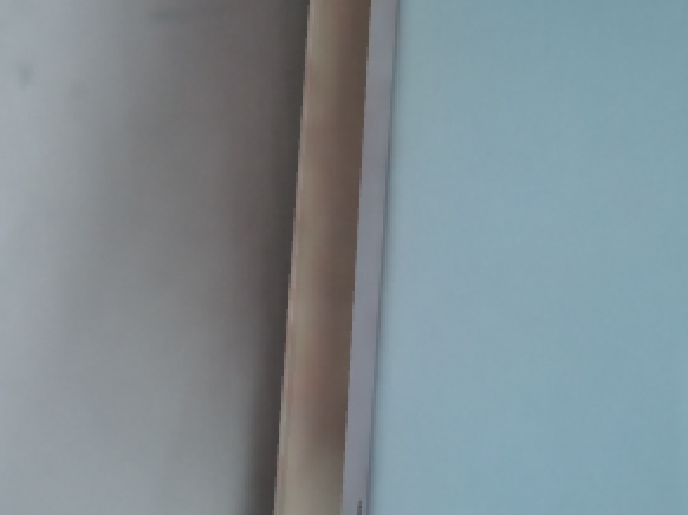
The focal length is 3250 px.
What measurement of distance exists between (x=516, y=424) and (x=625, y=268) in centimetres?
1.4

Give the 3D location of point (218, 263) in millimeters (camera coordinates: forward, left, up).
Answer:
(299, 11, -1)

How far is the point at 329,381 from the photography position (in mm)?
284

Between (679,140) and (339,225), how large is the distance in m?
0.053

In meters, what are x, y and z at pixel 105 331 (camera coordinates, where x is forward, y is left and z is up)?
(0.298, 0.022, -0.007)

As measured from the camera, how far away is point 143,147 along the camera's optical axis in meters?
0.299

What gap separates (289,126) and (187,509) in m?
0.036

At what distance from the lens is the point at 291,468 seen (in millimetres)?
284

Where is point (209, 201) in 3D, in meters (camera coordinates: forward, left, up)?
(0.299, 0.012, 0.005)

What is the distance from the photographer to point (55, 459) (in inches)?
11.67

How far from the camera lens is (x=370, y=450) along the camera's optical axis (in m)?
0.235

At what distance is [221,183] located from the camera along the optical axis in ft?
0.982

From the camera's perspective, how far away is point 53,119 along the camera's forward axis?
0.299m

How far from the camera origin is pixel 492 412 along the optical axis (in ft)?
0.769

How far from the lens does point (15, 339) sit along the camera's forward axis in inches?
11.69
